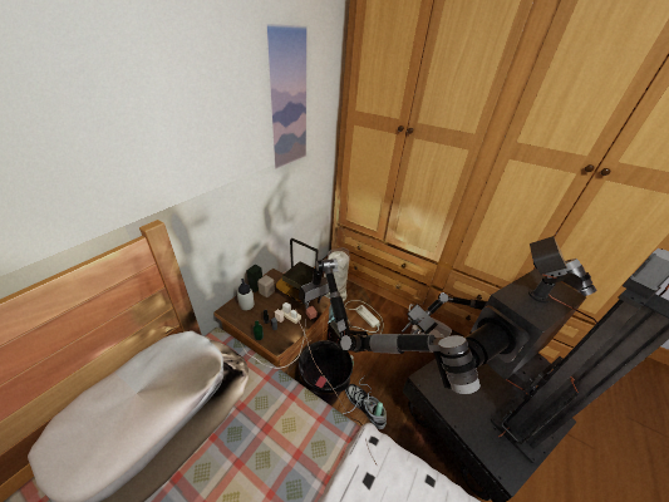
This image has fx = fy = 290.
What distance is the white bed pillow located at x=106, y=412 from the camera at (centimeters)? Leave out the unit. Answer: 98.7
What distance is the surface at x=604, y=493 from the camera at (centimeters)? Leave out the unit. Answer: 143.4
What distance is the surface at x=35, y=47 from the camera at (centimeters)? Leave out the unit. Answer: 69.5
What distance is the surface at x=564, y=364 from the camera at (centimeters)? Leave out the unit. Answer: 97.2
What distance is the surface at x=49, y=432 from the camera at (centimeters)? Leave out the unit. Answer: 92.8
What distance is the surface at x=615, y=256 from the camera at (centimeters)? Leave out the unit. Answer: 140.2
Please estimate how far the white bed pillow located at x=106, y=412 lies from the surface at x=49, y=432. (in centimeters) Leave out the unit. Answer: 15.5
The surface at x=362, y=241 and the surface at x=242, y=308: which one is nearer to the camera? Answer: surface at x=242, y=308
